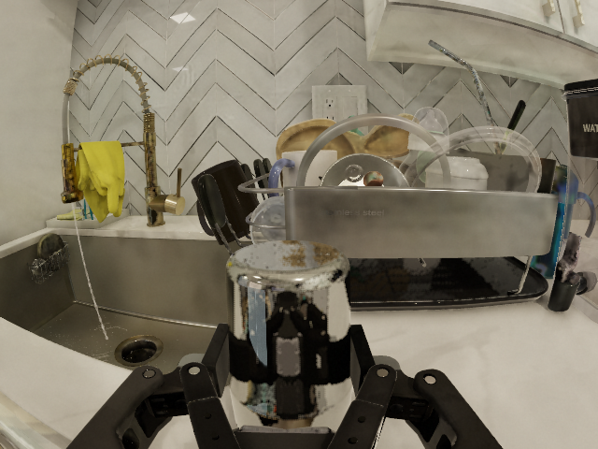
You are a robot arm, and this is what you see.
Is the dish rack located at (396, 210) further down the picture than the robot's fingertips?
No

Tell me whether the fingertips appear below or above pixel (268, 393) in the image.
Above

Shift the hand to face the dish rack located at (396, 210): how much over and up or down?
Right: 0.088 meters, up: 0.049 meters

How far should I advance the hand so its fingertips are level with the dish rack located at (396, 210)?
~0.103 meters

